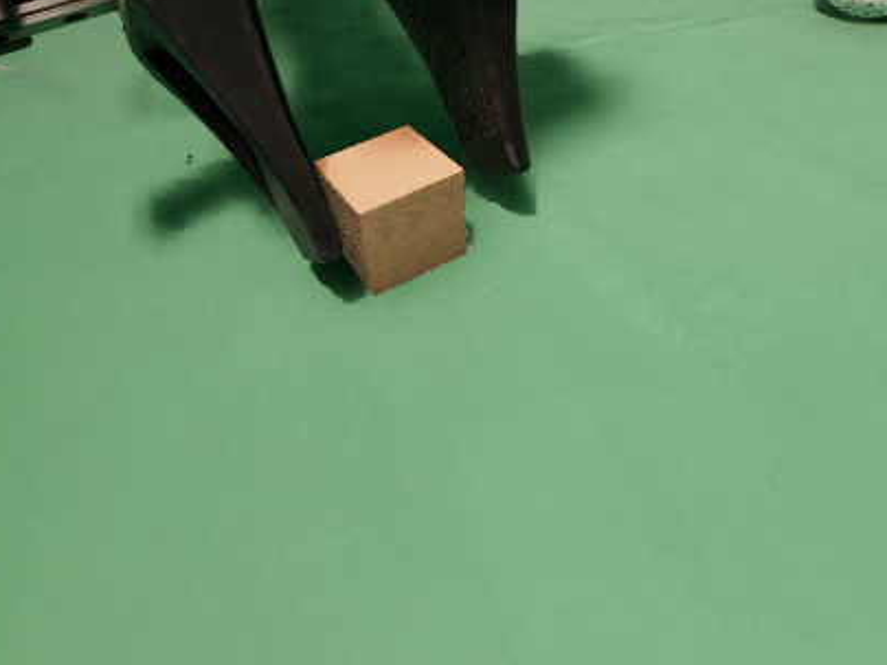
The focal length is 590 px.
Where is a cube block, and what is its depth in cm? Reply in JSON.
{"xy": [422, 203], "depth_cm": 15.2}
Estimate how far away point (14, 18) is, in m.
0.125
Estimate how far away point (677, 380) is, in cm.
13.0
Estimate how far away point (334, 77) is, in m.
0.275
